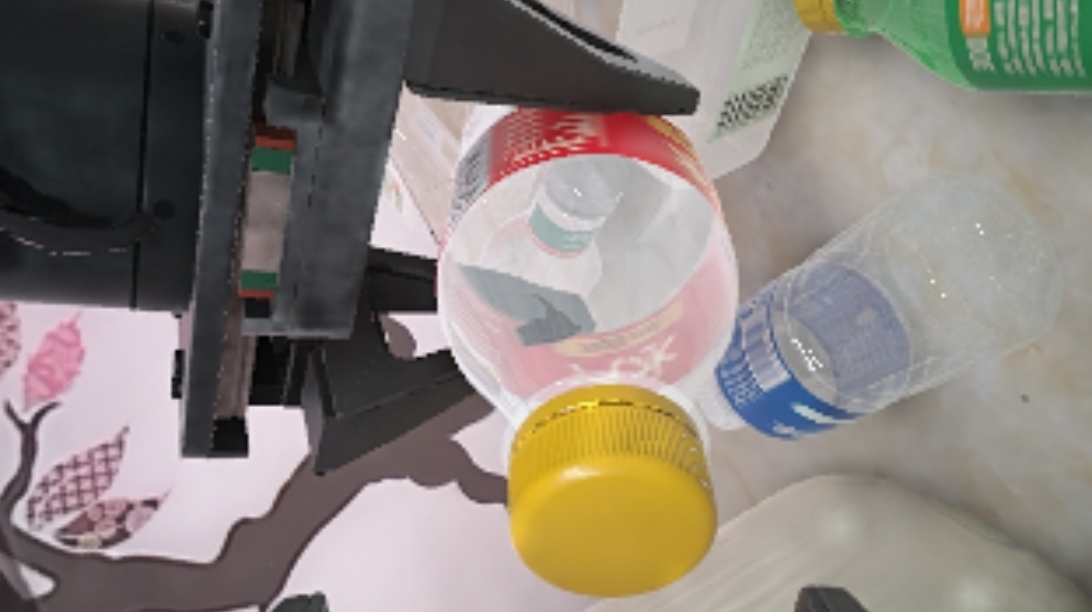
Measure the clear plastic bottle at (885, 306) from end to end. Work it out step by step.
Real span ≈ 12.9 cm
Edge pixels: (714, 392), (1042, 228)
Apparent span = √((1042 − 714)² + (392 − 228)²) = 367 px
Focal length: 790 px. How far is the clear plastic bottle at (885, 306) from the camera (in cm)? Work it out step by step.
Depth = focal length × real span / apparent span = 790 × 12.9 / 367 = 27.8 cm
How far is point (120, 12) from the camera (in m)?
0.129
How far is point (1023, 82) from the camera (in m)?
0.200
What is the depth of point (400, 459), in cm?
66.7
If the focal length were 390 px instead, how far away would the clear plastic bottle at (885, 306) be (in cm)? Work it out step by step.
Depth = focal length × real span / apparent span = 390 × 12.9 / 367 = 13.7 cm
